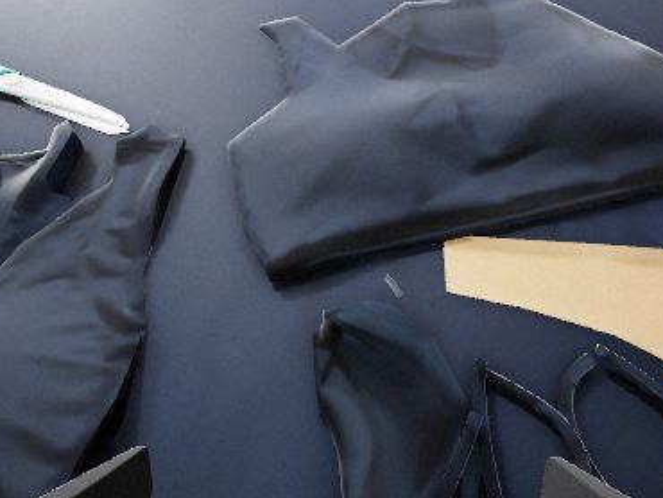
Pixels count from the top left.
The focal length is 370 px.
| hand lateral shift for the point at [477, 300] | right by 7.3 centimeters |
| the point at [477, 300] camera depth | 21.2 centimeters |
